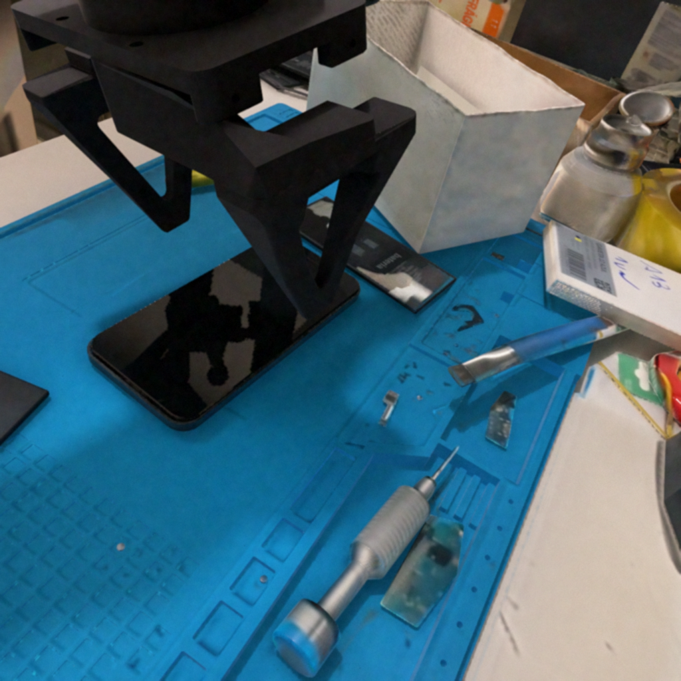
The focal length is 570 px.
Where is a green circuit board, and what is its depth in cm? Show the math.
Location: (417, 596)
Opposite edges: (405, 557), (450, 582)
Apparent span = √((450 − 405)² + (582 − 557)²) = 51 px
Actual span ≈ 1.9 cm
Distance = focal length × actual span ÷ apparent span = 570 × 1.9 ÷ 51 = 21.2 cm
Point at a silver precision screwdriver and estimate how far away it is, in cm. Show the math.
Location: (396, 526)
Opposite edges: (287, 662), (418, 481)
Apparent span = √((418 − 287)² + (662 − 481)²) = 223 px
Actual span ≈ 8.3 cm
Distance = focal length × actual span ÷ apparent span = 570 × 8.3 ÷ 223 = 21.2 cm
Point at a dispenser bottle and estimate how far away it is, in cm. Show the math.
Location: (588, 183)
Opposite edges: (572, 228), (646, 89)
Apparent span = √((646 − 572)² + (228 − 89)²) = 157 px
Actual span ≈ 11.5 cm
Distance = focal length × actual span ÷ apparent span = 570 × 11.5 ÷ 157 = 41.8 cm
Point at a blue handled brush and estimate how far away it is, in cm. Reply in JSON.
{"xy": [596, 324], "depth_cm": 32.7}
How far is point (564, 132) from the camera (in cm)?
34.8
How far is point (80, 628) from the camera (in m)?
0.186
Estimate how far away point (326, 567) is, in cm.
21.5
